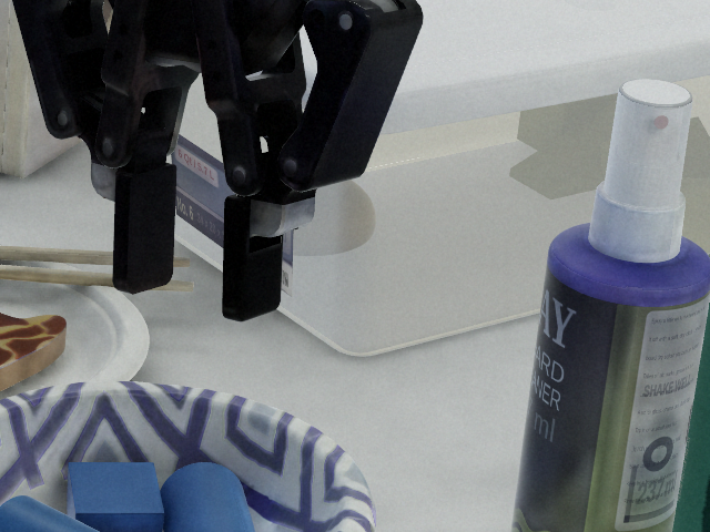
**Question:** Give the depth of the wooden chopstick located at <21, 273> relative to the camera.
1) 75 cm
2) 108 cm
3) 36 cm
4) 52 cm
**Answer:** 2) 108 cm

**Question:** Does the point at <257, 228> fall at a range of less than 110 cm from the camera?
1) No
2) Yes
**Answer:** 2) Yes

**Question:** Has the point at <510, 329> got more than 60 cm of space between it and the camera?
1) Yes
2) No
**Answer:** 1) Yes

**Question:** Find the distance between the point at <193, 153> and the camera.
1) 57 cm
2) 112 cm
3) 222 cm
**Answer:** 2) 112 cm

**Question:** Can you tell how far the point at <344, 8> is from the camera?
1) 202 cm
2) 78 cm
3) 125 cm
4) 326 cm
**Answer:** 2) 78 cm

**Question:** Not the pixel distance, the real one: how far is the point at <503, 326> from the wooden chopstick located at <21, 273>?
1) 19 cm
2) 38 cm
3) 10 cm
**Answer:** 1) 19 cm

